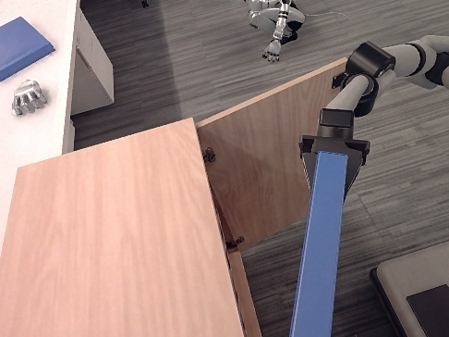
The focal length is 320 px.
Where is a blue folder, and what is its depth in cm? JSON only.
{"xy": [327, 236], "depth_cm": 34.7}
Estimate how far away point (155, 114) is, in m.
2.06
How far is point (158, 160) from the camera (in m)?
0.69
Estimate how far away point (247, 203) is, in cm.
114.1
